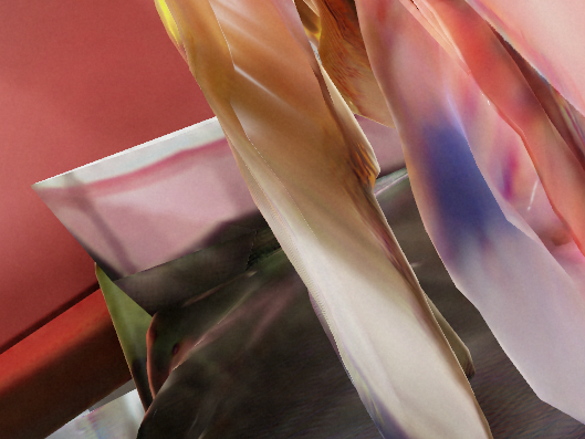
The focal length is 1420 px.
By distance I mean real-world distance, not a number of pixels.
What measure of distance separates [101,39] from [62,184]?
0.625 feet

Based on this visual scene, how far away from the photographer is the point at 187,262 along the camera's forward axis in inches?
16.08

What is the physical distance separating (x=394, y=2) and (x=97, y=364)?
1.202 feet

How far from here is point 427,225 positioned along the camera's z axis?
20.4 centimetres

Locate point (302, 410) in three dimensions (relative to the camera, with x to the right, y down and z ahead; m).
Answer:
(0.002, 0.043, 0.318)

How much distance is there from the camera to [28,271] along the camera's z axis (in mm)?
520

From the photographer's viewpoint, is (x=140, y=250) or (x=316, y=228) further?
(x=140, y=250)

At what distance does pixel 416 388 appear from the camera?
0.235 metres

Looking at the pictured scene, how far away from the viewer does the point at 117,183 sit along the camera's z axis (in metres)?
0.418

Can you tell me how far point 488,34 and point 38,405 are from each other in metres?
0.382

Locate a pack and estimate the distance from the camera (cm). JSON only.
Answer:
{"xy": [309, 155], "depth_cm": 22.8}

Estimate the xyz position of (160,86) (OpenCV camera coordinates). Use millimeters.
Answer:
(-53, -53, 571)

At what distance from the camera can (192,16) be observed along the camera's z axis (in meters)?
0.227

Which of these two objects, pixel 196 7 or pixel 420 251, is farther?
pixel 420 251

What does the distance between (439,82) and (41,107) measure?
1.369 feet

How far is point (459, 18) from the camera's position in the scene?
184 millimetres

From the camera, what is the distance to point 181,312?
0.412 meters

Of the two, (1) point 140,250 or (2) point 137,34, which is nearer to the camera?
(1) point 140,250
